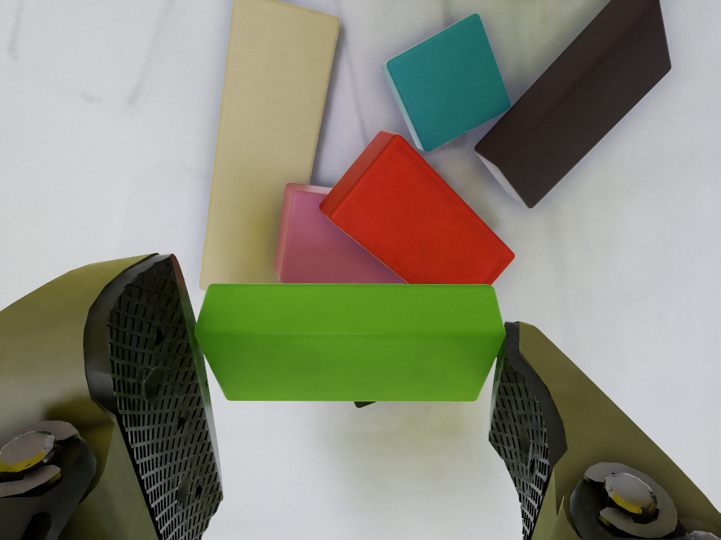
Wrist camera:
So is the red block at (433, 234) further from the camera than 200 millimetres, would you say? (Y/N)
=> N.
is point (139, 426) more distant from the lens than the teal block at (463, 91)
(Y/N)
=> N.
distance from camera to the green block at (460, 356)?
=> Depth: 92 millimetres.
Tell me if the dark brown block at (601, 86) is farther away than point (296, 394). (Y/N)
=> Y.
